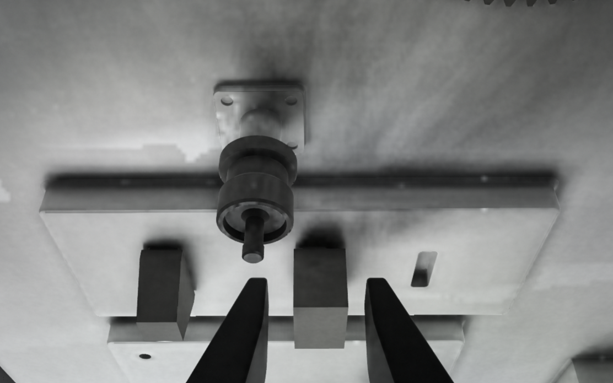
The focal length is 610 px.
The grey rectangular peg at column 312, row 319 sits 139 millimeters from the camera.
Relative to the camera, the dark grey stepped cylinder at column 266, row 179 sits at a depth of 105 millimeters.
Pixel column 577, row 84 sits 118 millimeters from the camera.
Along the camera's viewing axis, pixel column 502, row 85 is 118 millimeters out.
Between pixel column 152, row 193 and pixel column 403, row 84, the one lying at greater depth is pixel column 152, row 193.
